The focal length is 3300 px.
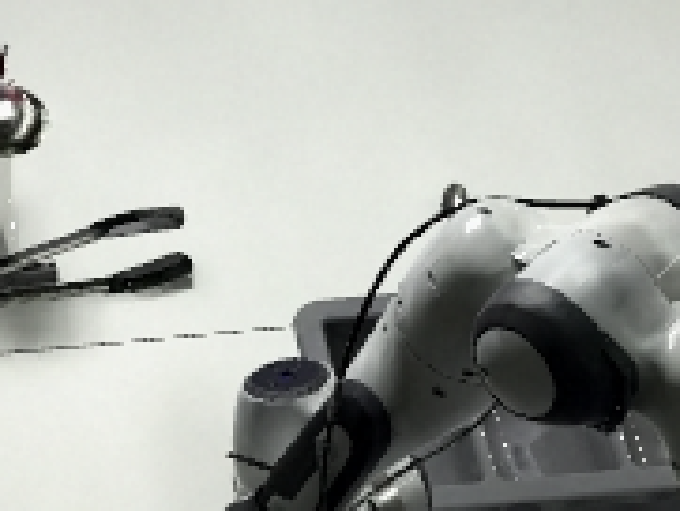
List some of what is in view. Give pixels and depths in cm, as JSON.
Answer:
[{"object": "silver ladle", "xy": [5, 110], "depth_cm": 310.1}]

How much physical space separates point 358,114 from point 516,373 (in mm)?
1409

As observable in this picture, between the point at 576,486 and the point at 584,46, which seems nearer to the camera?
the point at 576,486

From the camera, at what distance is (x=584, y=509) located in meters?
2.969

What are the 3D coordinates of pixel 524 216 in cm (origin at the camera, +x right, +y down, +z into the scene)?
(12.9, -2.8, 232.1)

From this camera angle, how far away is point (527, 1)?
3784mm

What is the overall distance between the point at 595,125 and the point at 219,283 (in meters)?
0.496

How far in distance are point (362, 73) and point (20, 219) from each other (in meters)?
0.459

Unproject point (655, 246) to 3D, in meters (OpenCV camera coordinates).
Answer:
(0.214, -0.006, 2.246)

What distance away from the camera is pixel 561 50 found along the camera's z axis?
12.140 ft

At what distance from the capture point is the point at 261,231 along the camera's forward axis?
11.183 ft

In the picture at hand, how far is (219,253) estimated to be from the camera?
3.375m

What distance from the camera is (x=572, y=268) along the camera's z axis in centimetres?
222.1

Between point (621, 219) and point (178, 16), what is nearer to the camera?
point (621, 219)

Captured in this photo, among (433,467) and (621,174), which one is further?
(621,174)

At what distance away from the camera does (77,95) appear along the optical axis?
11.842 feet

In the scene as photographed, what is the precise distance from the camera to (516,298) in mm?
2206

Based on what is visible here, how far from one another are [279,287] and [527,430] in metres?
0.333
